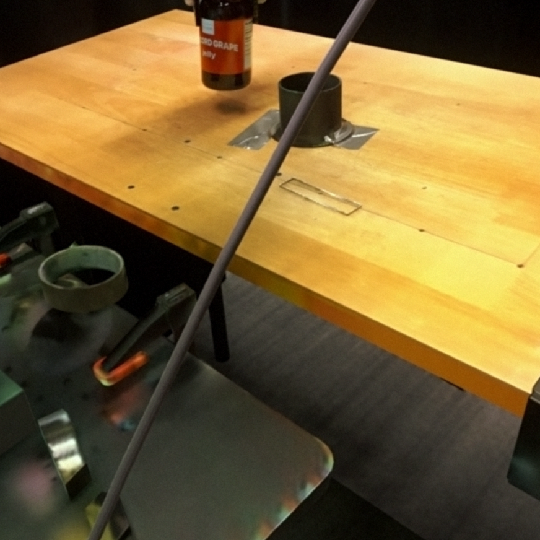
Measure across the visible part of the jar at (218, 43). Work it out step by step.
Actual size ≈ 7.0 cm
Edge pixels: (200, 43), (252, 43)
Size in pixels = 252 − 200 = 52 px
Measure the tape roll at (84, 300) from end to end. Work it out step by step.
Actual size ≈ 8.0 cm
Edge pixels: (41, 286), (124, 266)
Size in pixels = √((124 − 41)² + (286 − 266)²) = 85 px
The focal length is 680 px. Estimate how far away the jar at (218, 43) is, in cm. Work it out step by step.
Depth = focal length × actual size ÷ size in pixels = 680 × 7.0 ÷ 52 = 91.5 cm
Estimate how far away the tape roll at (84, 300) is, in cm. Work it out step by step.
Depth = focal length × actual size ÷ size in pixels = 680 × 8.0 ÷ 85 = 64.0 cm
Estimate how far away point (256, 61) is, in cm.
114.2
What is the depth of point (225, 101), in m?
1.00
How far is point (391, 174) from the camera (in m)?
0.78
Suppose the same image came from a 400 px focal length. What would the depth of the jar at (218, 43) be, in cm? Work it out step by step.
Depth = focal length × actual size ÷ size in pixels = 400 × 7.0 ÷ 52 = 53.8 cm
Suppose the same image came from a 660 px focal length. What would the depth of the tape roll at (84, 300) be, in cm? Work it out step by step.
Depth = focal length × actual size ÷ size in pixels = 660 × 8.0 ÷ 85 = 62.1 cm
